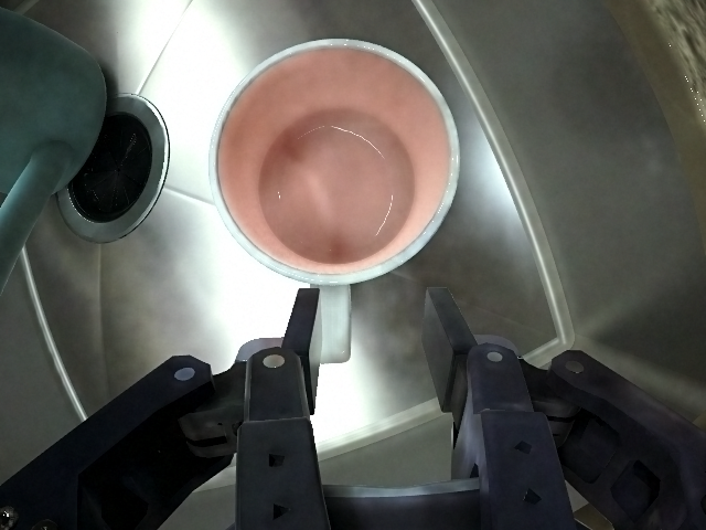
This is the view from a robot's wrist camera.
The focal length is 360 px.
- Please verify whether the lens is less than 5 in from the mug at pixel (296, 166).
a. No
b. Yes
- a. No
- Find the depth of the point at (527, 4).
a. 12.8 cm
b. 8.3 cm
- a. 12.8 cm
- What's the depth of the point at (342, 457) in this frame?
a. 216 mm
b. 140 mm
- a. 216 mm
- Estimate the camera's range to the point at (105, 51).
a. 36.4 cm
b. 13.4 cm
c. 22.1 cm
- c. 22.1 cm
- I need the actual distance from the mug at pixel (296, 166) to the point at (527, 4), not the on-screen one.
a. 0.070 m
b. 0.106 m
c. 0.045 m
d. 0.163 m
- d. 0.163 m
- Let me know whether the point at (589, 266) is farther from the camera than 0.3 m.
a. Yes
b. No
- b. No
